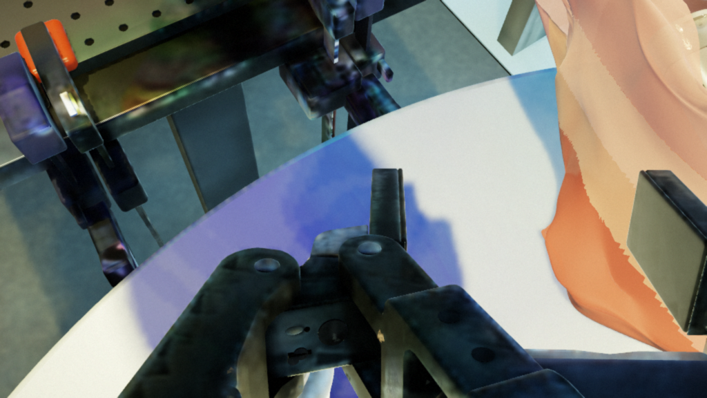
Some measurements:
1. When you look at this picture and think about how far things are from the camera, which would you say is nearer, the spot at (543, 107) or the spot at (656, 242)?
The spot at (656, 242)
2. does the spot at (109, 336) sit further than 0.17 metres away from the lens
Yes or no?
Yes
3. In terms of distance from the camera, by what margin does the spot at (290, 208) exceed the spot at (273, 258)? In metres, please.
0.238 metres
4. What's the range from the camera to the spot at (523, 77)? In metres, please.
0.399 metres
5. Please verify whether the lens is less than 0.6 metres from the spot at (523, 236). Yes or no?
Yes
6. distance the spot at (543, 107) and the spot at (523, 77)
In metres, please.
0.022 metres
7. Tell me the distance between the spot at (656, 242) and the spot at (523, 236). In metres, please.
0.210 metres
